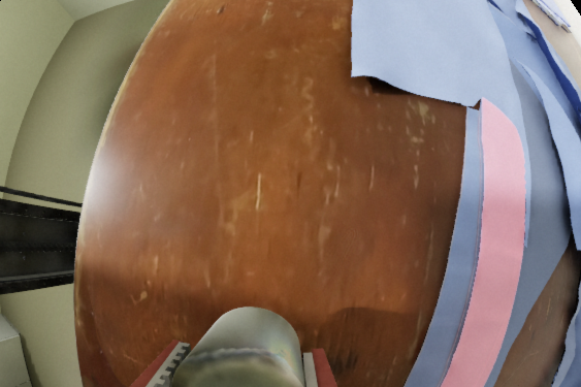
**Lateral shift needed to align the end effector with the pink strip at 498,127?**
0.183 m to the right, approximately.

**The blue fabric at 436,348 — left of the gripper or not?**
Nope

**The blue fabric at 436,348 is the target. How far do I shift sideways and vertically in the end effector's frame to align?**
The gripper should go 0.110 m to the right and 0.038 m down.

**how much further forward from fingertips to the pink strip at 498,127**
About 0.067 m, forward only.

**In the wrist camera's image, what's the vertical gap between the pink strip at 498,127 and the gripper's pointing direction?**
It's 0.116 m up.

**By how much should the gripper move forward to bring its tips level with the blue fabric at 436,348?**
0.047 m from the fingertips.

